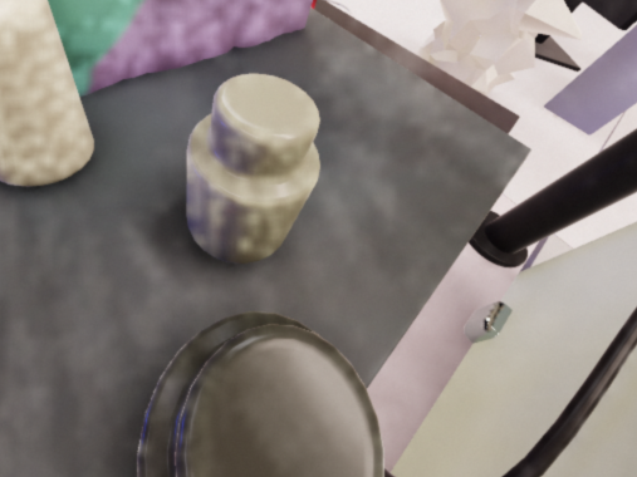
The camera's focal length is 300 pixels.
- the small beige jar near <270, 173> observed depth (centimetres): 5.5
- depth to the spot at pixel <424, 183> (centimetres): 12.3
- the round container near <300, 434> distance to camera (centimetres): 3.2
